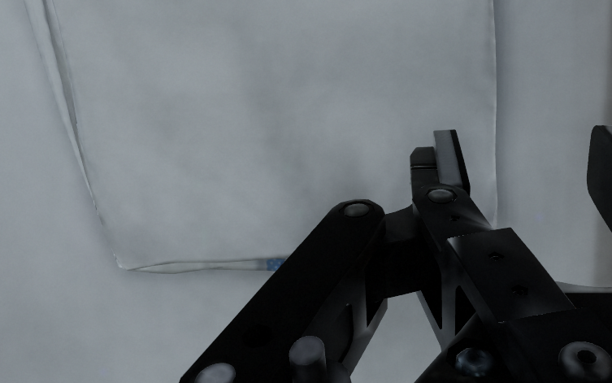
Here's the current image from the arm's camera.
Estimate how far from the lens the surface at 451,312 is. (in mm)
Roughly 102 mm from the viewpoint.
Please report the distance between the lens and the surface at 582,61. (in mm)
Roughly 204 mm.
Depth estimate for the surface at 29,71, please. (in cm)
It's about 23.8 cm away.
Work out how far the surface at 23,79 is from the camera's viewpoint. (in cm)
Roughly 24.0 cm from the viewpoint.
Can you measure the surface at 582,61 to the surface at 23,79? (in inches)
Around 8.7 in, point to point.
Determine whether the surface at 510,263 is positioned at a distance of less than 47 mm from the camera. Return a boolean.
False
